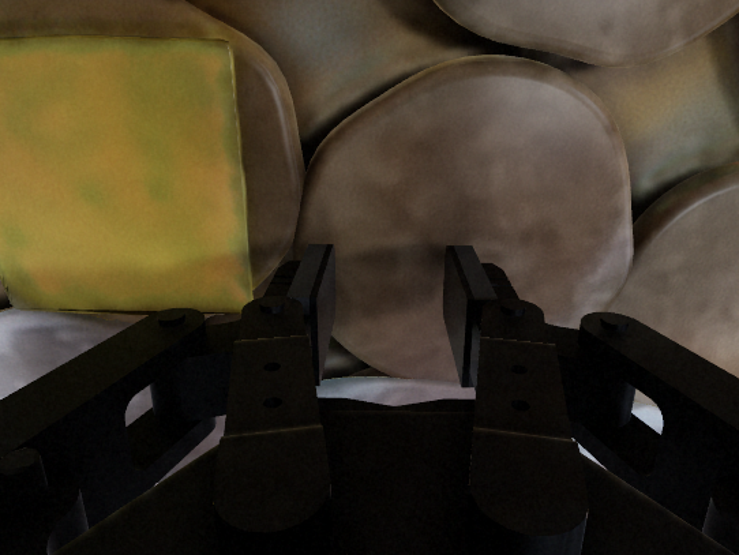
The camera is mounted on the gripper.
- Tell me if the yellow cheese slice @ x=59, y=141 is nearer to the camera than 3 inches. (yes/no)
- no
- hey which is further back, the spot at x=696, y=330 or the spot at x=64, y=385
- the spot at x=696, y=330
- Tell me how far it is between the spot at x=190, y=172 and the yellow cheese slice @ x=59, y=141. [inches]
- 1.3 inches
